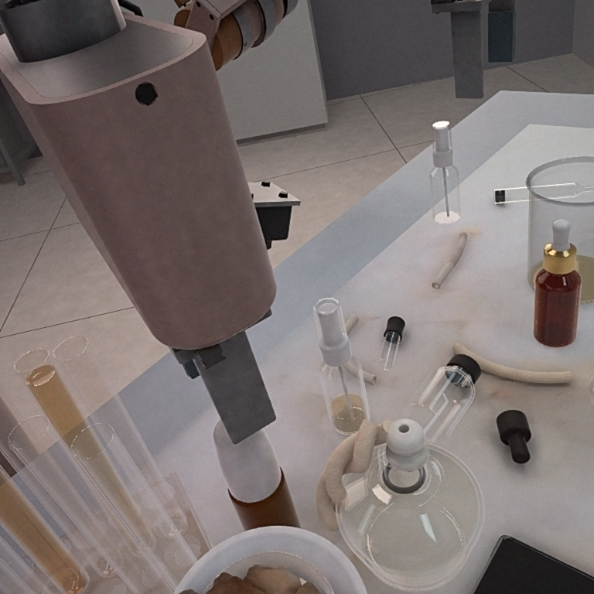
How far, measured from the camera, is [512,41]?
0.530 meters

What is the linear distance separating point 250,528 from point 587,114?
700 mm

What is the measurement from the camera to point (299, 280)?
599 millimetres

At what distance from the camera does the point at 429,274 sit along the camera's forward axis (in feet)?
1.813

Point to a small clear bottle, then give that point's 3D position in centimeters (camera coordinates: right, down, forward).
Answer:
[449, 179], at (14.9, -11.5, 58.5)

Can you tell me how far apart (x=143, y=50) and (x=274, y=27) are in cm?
48.9

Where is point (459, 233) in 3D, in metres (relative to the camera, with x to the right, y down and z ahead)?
(0.162, -0.064, 0.599)

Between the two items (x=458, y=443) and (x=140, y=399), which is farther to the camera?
(x=140, y=399)

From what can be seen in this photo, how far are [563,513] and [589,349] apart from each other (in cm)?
14.4

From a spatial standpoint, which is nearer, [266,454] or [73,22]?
[73,22]

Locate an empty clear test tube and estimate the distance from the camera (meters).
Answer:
[158,537], 0.259 meters

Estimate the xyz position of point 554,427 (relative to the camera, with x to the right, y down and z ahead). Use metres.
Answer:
(0.167, 0.085, 0.389)

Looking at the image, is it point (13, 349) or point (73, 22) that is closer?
point (73, 22)

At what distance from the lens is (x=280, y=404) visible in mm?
454

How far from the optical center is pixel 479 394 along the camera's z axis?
0.424m

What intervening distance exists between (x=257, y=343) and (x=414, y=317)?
0.449 feet

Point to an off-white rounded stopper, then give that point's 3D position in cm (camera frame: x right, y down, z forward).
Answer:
[410,445], at (5.3, 7.0, 28.0)

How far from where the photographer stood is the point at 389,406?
1.416 ft

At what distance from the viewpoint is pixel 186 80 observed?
0.476ft

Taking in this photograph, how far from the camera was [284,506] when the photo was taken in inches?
12.88

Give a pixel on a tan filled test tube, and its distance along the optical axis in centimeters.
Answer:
(42,541), 31.6 centimeters
